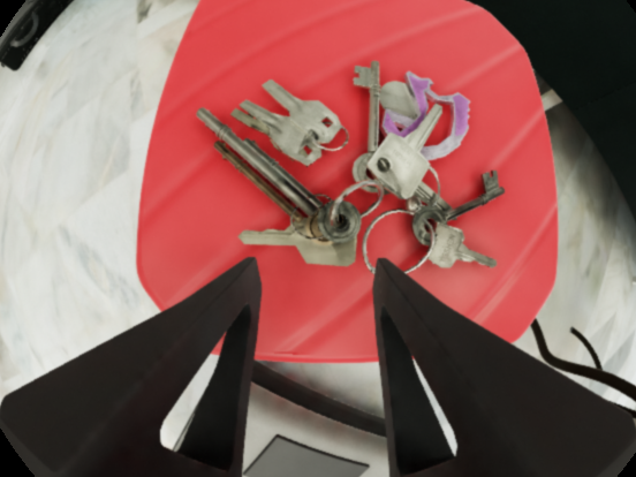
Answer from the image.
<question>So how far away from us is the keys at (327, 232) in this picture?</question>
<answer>11.1 centimetres</answer>
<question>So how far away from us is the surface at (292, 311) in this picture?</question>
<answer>12.1 centimetres</answer>
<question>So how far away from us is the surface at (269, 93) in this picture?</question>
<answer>11.9 centimetres</answer>
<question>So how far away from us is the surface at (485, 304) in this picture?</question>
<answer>12.8 centimetres</answer>
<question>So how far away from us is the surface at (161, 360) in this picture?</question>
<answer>3.0 centimetres</answer>
